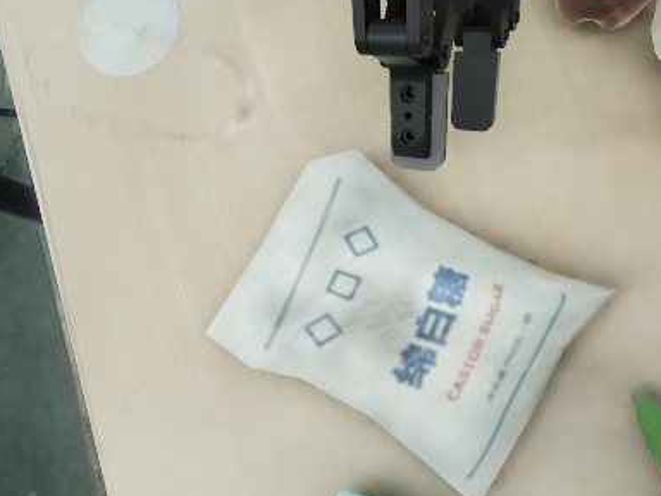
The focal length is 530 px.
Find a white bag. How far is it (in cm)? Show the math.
Position in the image: (474, 334)
Opposite edges: (270, 227), (540, 395)
Span in pixels = sqrt((540 - 270)^2 + (395 - 227)^2) = 318 px
Physical span ≈ 17.9 cm
Distance from the camera = focal length * physical span / span in pixels = 530 * 17.9 / 318 = 29.8 cm
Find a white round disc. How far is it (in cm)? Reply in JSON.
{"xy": [117, 42], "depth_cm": 37.3}
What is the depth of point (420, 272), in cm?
29.1
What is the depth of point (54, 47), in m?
0.381
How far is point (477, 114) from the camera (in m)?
0.271
